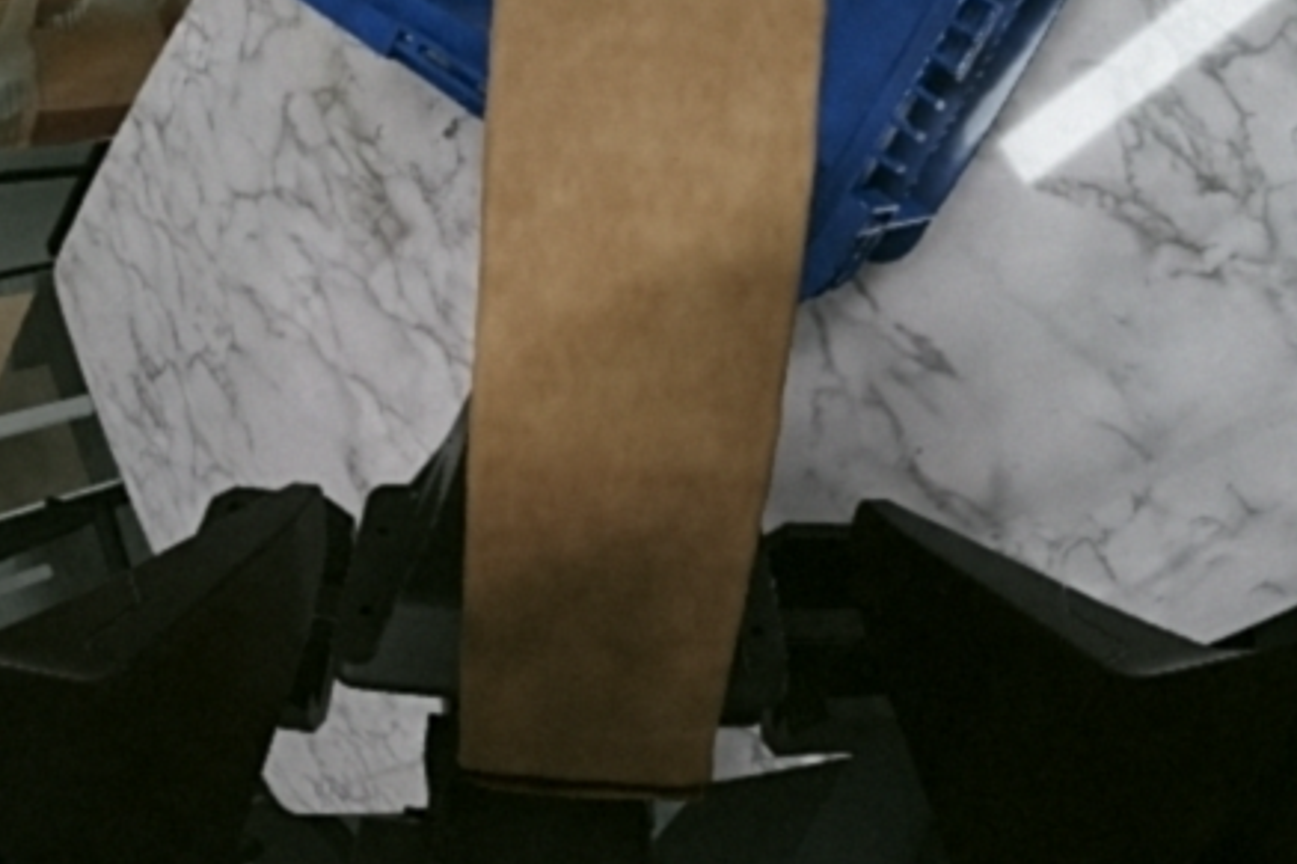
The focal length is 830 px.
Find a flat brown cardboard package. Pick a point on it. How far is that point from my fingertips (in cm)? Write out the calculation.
Where the fingertips would meet: at (595, 532), depth ≈ 11.1 cm
Flat brown cardboard package: at (648, 351), depth ≈ 8.1 cm
Ahead = object depth - fingertip depth = 8.1 - 11.1 = -3.0 cm
Right of the fingertips ≈ 0.3 cm
Down from the fingertips ≈ -2.5 cm
Distance = √(ahead² + right² + down²) = √((-3.0)² + 0.3² + (-2.5)²) = 3.9 cm
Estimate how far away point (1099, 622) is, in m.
0.07
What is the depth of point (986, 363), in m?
0.33
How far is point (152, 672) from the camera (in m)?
0.06
